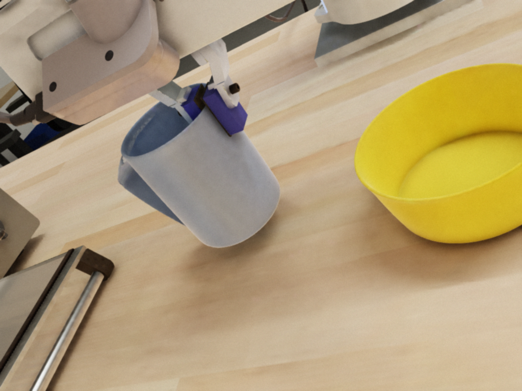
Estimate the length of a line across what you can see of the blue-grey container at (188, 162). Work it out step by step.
Real size ≈ 12.4 cm
Opposite edges: (133, 124), (269, 218)
Size in pixels = √((269 - 133)² + (218 - 124)²) = 165 px
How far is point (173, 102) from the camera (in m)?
0.332
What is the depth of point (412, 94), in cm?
34.6
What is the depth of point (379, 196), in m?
0.293
